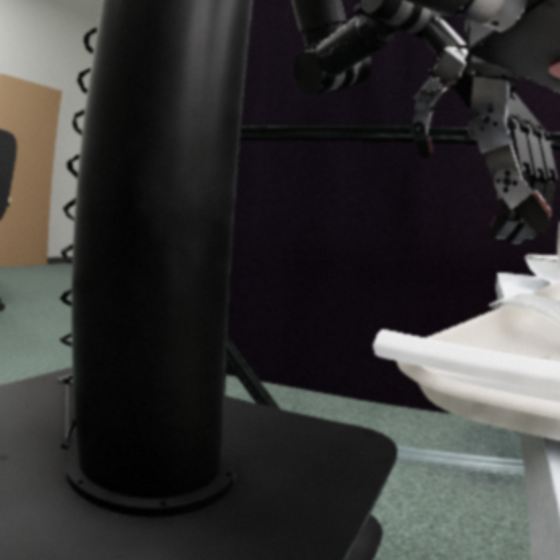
Distance from camera to pixel (483, 554) minus distance to pixel (234, 478): what is it (meters)? Leave out the unit.
Answer:
0.36
Looking at this photo, is the white chopstick @ (530, 367) or pixel (208, 123) farther from where the picture was taken?
Answer:
pixel (208, 123)
How much distance separates the camera from pixel (250, 120) (meters)? Leave out the unit.
Answer:
1.89
